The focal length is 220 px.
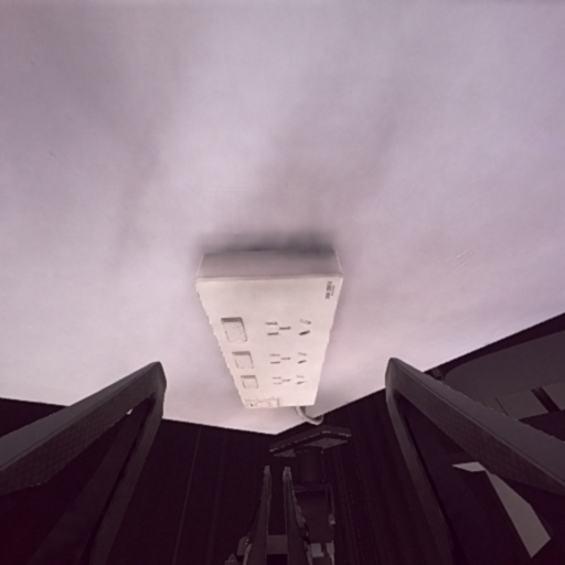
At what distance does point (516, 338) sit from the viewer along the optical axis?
0.613m

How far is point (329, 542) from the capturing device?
38.5cm

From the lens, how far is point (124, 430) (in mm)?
80

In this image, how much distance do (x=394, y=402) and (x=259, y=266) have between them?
92mm

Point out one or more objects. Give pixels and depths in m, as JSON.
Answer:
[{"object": "white power strip", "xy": [275, 356], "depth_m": 0.186}]

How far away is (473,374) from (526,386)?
0.305 m

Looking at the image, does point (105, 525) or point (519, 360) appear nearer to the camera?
point (105, 525)

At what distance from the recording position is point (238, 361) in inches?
7.40

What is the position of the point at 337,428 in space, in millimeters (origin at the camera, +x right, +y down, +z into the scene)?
(117, 315, 478)

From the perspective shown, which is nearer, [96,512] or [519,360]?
[96,512]

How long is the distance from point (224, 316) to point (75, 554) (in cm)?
10.2

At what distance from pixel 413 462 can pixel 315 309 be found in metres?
0.085

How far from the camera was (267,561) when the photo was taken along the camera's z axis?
0.693 ft

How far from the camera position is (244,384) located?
0.222 meters

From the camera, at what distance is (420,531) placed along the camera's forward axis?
1.267 m

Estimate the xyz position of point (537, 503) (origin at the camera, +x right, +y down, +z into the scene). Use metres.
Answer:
(0.048, 0.042, 0.042)

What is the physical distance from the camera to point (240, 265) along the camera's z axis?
13.2cm

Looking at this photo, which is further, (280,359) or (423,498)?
(280,359)
